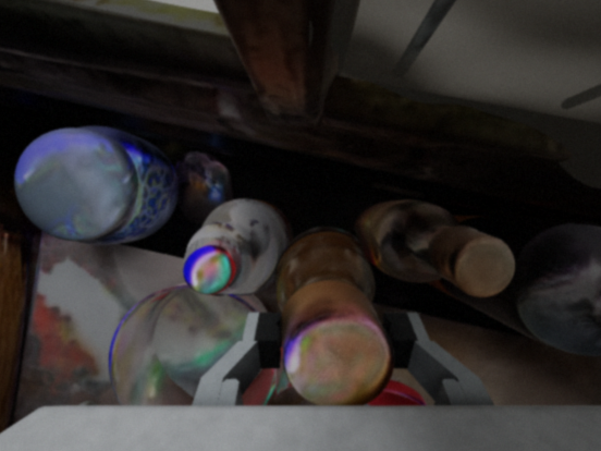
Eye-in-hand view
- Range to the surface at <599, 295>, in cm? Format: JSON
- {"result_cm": 16.2}
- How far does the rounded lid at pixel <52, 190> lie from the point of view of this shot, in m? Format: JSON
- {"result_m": 0.278}
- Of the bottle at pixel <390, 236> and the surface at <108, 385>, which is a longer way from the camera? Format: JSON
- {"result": "surface at <108, 385>"}
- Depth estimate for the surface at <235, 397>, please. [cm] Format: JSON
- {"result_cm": 9.9}
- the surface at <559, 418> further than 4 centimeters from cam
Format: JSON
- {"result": true}
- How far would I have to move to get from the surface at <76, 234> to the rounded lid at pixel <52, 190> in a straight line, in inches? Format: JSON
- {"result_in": 1.8}
